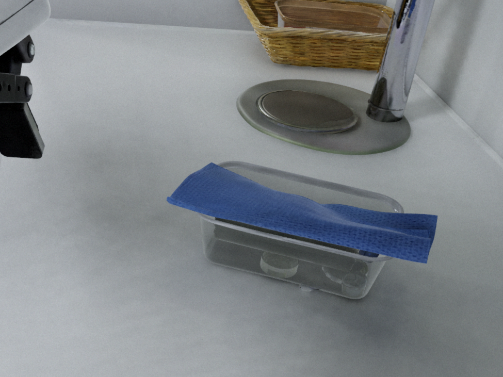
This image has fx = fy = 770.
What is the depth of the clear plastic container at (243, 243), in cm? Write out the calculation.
Physical span ≈ 14.5 cm
Edges: (202, 238), (376, 278)
Span in pixels = √((376 - 202)² + (278 - 238)²) = 179 px
Depth = focal length · physical span / span in pixels = 770 · 14.5 / 179 = 62.4 cm
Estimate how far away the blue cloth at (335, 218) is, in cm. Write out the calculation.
Physical span ≈ 19.5 cm
Edges: (182, 182), (432, 241)
Span in pixels = √((432 - 182)² + (241 - 182)²) = 257 px
Depth = focal length · physical span / span in pixels = 770 · 19.5 / 257 = 58.4 cm
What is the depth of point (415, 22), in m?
0.893
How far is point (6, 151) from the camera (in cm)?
37.8
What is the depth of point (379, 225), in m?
0.632
